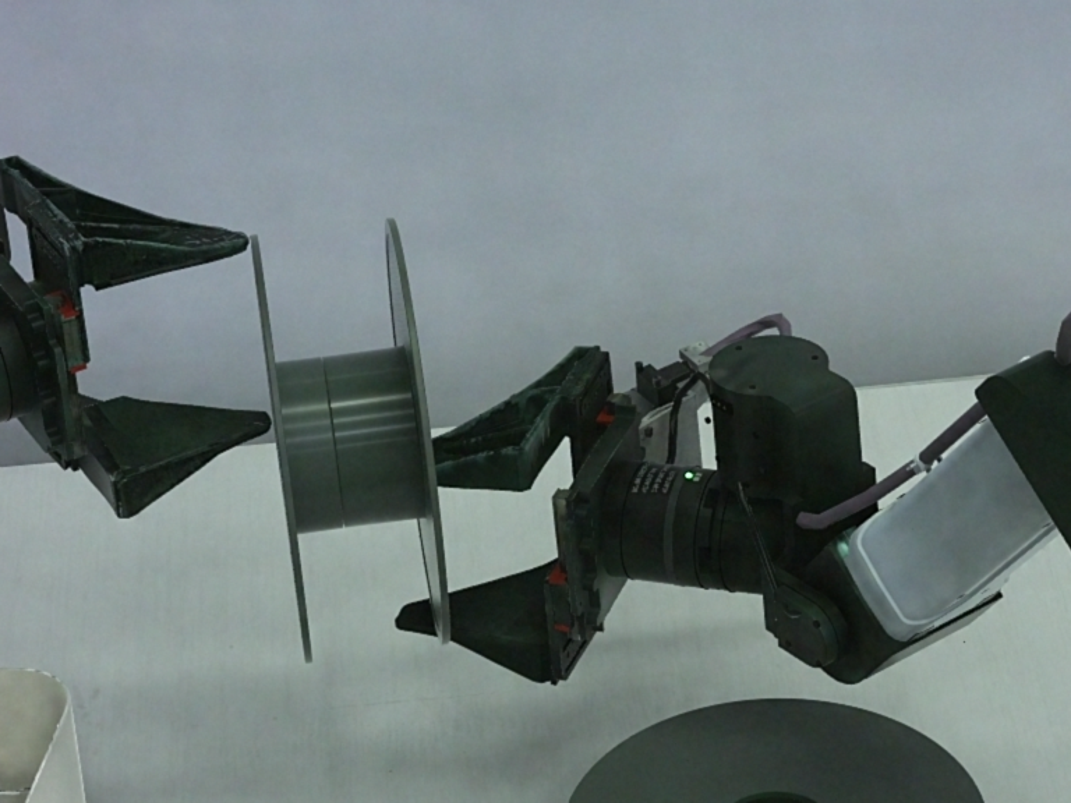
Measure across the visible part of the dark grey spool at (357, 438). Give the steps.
Physical size ≈ 6.8 cm
Opposite edges: (276, 449), (430, 429)
Size in pixels = √((430 - 276)² + (449 - 429)²) = 155 px
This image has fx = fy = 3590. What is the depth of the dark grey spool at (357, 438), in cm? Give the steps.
Distance = focal length · physical size / size in pixels = 3590 · 6.8 / 155 = 157.5 cm
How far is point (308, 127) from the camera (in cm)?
203.7
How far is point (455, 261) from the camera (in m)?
2.095
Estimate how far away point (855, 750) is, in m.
1.727
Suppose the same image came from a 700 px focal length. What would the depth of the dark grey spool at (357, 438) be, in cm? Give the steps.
Distance = focal length · physical size / size in pixels = 700 · 6.8 / 155 = 30.7 cm
